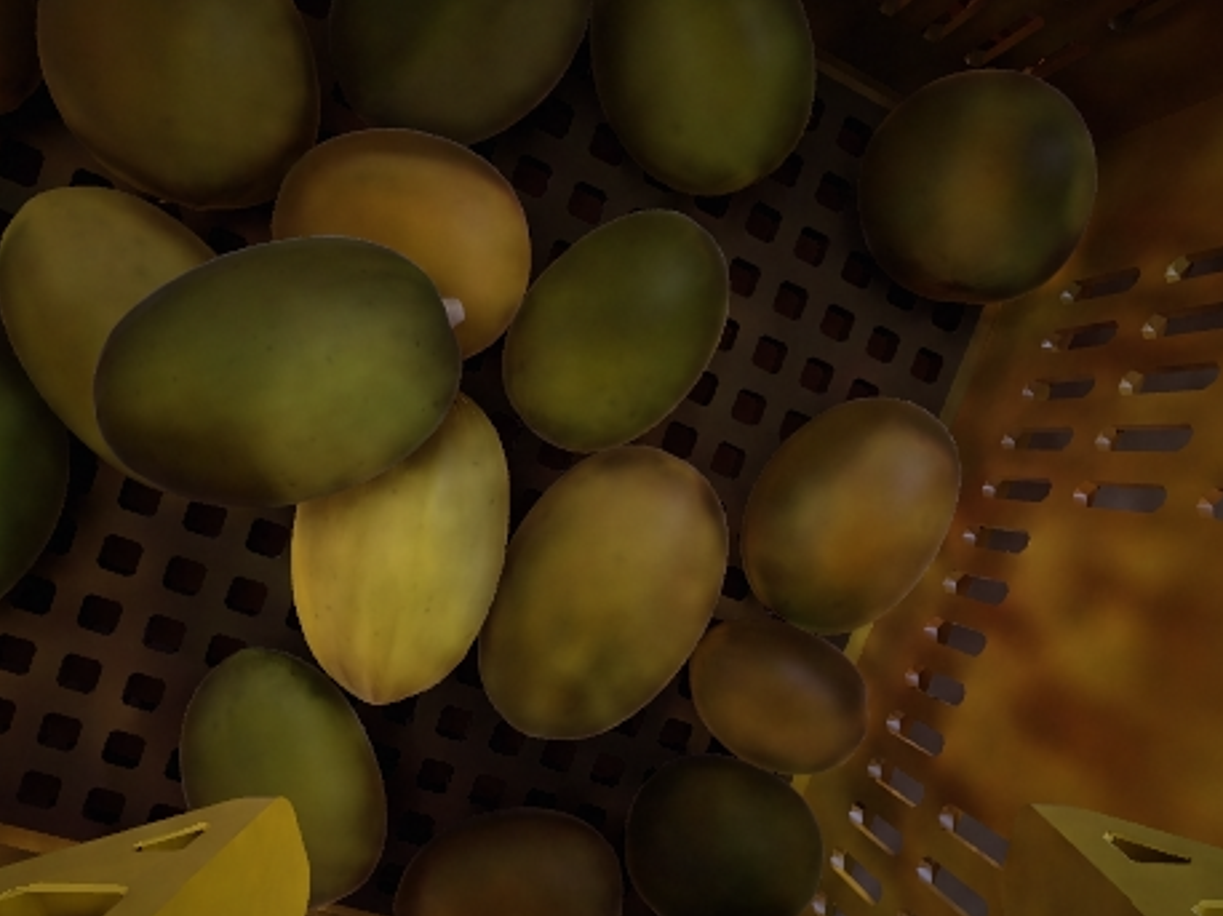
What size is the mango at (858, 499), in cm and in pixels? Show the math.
Real size: about 7.9 cm
Edges: (774, 612), (926, 410)
Size in pixels = sqrt((926 - 774)^2 + (612 - 410)^2) = 253 px
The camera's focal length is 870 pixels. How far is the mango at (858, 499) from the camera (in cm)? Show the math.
Depth = focal length * real size / size in pixels = 870 * 7.9 / 253 = 27.2 cm
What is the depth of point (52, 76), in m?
0.201
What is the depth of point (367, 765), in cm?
25.4
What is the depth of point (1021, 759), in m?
0.230
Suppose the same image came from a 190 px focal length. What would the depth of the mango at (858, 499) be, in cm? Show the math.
Depth = focal length * real size / size in pixels = 190 * 7.9 / 253 = 5.9 cm
